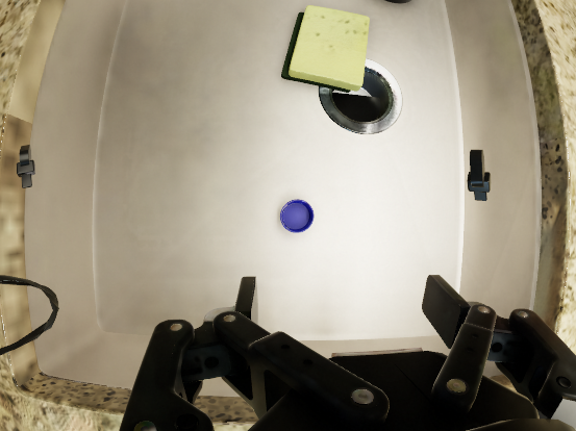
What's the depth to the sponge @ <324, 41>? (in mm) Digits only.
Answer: 259
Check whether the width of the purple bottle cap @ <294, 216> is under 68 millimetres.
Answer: yes
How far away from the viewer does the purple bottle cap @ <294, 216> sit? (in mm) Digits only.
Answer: 295
